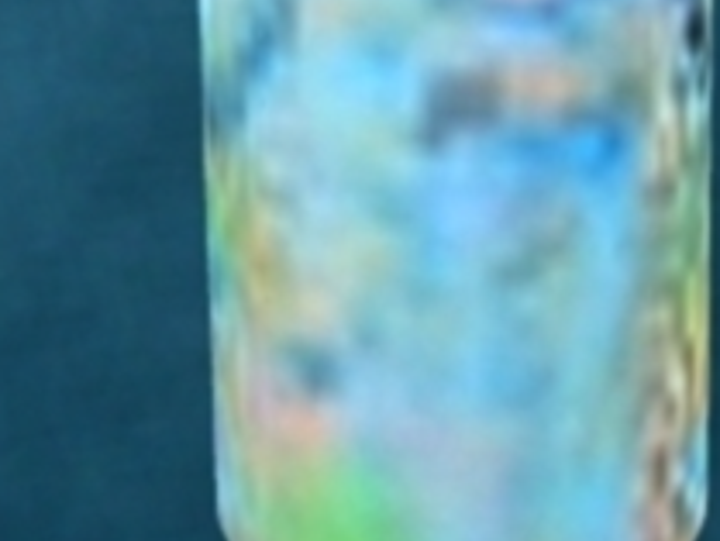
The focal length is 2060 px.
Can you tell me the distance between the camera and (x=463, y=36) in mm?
197

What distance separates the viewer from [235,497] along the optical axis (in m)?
0.222

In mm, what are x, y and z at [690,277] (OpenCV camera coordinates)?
(35, 1, 215)

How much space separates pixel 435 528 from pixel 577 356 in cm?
2.2

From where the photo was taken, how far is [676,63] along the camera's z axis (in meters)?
0.208

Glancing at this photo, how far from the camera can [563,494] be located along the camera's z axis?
8.18 inches

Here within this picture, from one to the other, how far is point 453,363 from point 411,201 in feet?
0.055

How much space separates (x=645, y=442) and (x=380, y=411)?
2.8 centimetres

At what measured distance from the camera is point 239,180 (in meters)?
0.212

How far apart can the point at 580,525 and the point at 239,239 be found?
0.046m

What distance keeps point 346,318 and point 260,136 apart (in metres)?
0.020

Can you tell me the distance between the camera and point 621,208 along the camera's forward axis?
0.205 metres

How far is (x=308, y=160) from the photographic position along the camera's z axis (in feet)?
0.670

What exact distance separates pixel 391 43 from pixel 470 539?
0.050 metres

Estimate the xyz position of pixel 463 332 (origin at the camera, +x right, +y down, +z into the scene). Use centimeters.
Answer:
(1.0, 0.6, 20.3)

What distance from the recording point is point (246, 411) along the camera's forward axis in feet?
0.714

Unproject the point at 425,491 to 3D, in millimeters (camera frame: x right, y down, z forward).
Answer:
(7, 22, 207)

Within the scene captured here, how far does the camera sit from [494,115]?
0.198m
